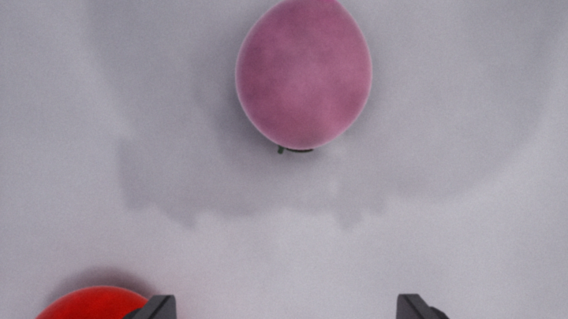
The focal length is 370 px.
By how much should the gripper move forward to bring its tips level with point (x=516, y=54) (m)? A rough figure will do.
0.07 m
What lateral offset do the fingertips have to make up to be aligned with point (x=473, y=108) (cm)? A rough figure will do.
11 cm to the right
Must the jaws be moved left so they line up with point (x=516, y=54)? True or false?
False
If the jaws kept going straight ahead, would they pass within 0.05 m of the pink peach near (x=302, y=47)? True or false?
False
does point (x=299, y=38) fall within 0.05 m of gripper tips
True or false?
False
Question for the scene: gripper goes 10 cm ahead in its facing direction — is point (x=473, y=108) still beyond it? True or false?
False
